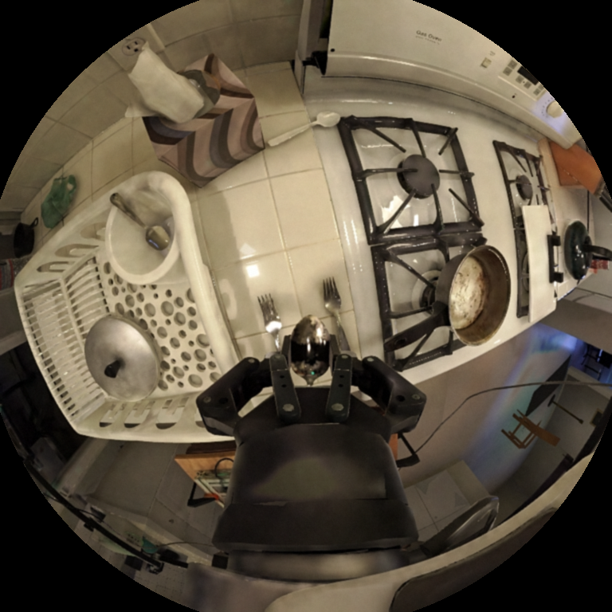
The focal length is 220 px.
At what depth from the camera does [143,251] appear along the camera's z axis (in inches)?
9.45

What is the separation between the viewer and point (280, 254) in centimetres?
30.9

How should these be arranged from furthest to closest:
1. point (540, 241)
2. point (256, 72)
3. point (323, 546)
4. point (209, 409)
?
point (540, 241) → point (256, 72) → point (209, 409) → point (323, 546)

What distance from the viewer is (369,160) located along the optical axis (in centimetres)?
32.1

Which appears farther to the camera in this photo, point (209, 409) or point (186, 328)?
point (186, 328)

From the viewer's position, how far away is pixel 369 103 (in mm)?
270

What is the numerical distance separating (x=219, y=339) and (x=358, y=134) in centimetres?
38.1

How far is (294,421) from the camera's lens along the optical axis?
0.334 feet

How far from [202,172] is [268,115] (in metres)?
0.14

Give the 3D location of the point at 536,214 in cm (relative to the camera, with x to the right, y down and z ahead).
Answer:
(57.2, -22.6, 30.4)

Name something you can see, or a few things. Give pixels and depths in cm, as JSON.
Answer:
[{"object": "striped tissue box", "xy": [186, 150], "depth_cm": 16.5}, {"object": "burner grate", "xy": [387, 315], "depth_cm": 33.7}, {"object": "silver spoon", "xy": [308, 347], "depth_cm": 18.4}, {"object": "cooking pot", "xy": [473, 291], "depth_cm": 32.7}, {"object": "white dish rack", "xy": [123, 250], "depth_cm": 20.2}, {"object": "long silver utensil", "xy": [273, 329], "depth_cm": 32.9}]

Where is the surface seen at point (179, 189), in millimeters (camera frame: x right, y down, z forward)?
(-124, -115, 174)

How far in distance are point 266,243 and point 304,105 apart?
0.788ft

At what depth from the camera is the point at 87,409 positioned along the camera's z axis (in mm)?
268

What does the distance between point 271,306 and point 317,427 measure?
0.867 feet

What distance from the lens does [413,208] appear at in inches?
13.44

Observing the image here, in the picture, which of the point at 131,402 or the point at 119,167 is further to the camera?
the point at 131,402

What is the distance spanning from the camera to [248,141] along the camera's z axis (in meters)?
0.22
